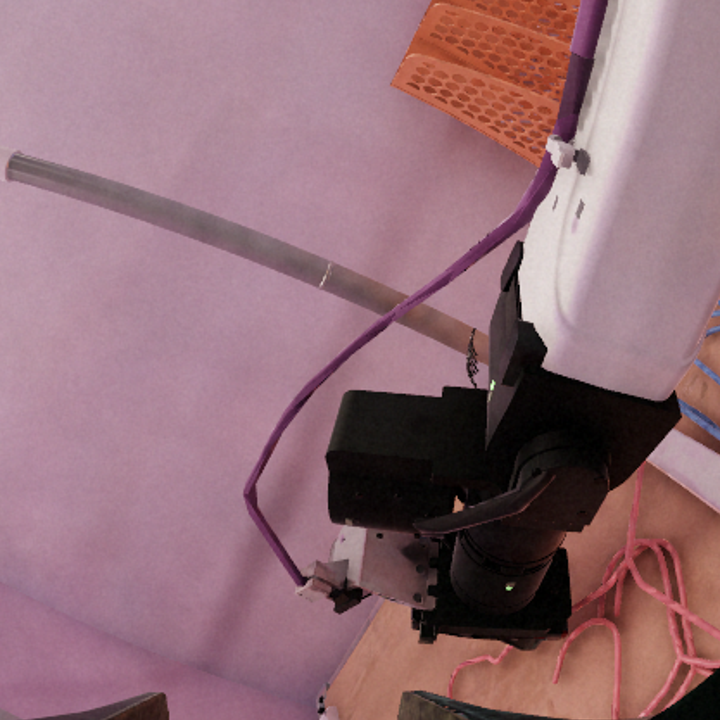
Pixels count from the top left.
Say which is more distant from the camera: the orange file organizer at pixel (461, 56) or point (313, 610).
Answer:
Point (313, 610).
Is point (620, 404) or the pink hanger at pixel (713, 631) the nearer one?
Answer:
Point (620, 404).
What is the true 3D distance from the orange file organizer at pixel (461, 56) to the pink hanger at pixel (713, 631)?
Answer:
Approx. 0.601 m.
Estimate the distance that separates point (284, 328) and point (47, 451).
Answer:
Approx. 0.347 m.
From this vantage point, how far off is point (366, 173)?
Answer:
Approx. 0.619 m.
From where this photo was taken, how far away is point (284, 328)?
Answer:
Approx. 0.619 m.
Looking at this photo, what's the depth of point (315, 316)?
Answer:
Approx. 0.624 m.
